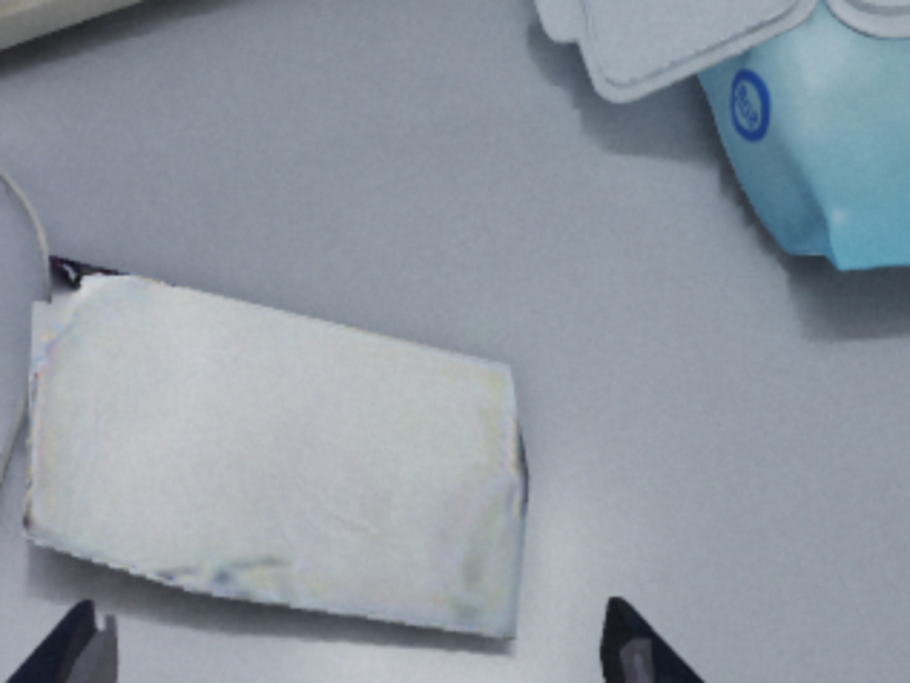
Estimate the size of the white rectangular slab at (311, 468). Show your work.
Actual span ≈ 11.4 cm
Opposite edges: (29, 401), (525, 520)
Span in pixels = √((525 - 29)² + (520 - 401)²) = 510 px
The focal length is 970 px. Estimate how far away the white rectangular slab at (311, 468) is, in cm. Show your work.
Distance = focal length · actual span / span in pixels = 970 · 11.4 / 510 = 21.7 cm
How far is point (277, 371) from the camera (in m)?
0.24
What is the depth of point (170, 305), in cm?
24.5
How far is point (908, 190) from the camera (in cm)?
25.4
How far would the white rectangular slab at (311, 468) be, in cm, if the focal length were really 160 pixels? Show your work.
Distance = focal length · actual span / span in pixels = 160 · 11.4 / 510 = 3.6 cm
